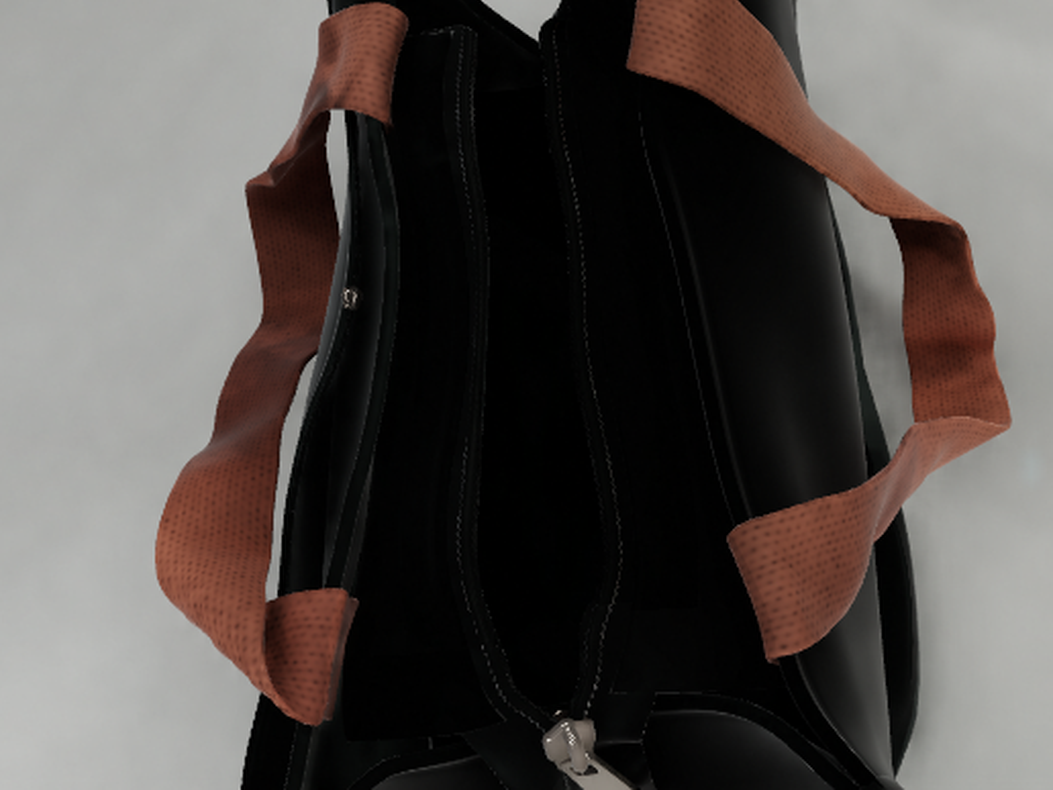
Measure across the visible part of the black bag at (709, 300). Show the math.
Physical size ≈ 20.2 cm
Endpoints: (263, 300), (989, 300)
Apparent size = 989 − 263 = 726 px
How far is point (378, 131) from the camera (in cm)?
29.1
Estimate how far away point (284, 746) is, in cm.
30.0
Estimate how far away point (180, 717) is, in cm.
45.9
